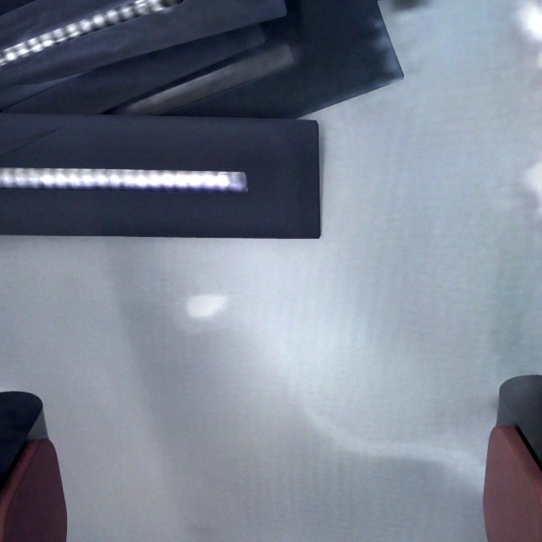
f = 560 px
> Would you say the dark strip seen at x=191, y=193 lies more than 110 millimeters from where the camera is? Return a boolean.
true
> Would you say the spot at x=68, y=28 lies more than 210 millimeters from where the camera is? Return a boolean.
false
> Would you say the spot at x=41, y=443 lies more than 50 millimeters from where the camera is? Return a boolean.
true
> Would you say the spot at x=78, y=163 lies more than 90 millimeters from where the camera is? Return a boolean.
true
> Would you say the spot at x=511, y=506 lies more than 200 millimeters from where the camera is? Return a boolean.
false
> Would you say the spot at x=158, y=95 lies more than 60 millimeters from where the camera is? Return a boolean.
true
